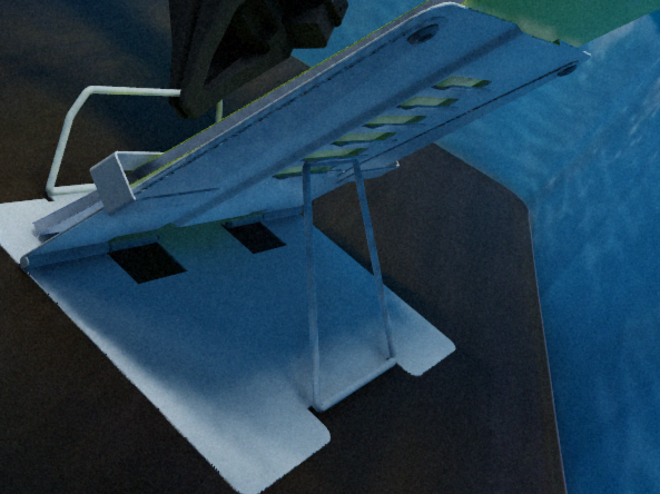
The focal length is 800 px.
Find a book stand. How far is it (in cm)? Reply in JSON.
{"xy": [191, 347], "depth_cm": 31.9}
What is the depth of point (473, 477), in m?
0.35
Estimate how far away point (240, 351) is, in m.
0.34
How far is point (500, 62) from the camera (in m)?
0.31
